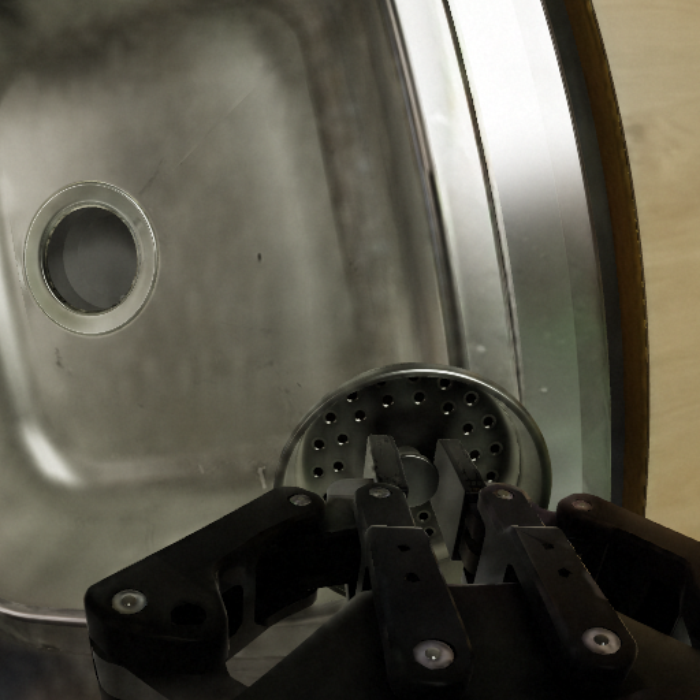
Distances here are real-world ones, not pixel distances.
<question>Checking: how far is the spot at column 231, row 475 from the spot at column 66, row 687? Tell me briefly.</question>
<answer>Roughly 200 mm.</answer>
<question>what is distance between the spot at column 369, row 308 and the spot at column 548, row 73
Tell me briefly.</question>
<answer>They're about 203 mm apart.</answer>
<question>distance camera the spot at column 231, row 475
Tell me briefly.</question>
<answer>Depth: 392 mm.</answer>
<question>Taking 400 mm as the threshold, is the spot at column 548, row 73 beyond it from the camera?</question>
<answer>nope</answer>
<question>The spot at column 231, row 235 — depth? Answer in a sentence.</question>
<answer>The camera is 362 mm from the spot at column 231, row 235.</answer>
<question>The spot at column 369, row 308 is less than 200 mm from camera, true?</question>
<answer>nope</answer>
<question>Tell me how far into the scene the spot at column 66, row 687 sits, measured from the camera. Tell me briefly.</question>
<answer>Roughly 284 mm from the viewpoint.</answer>
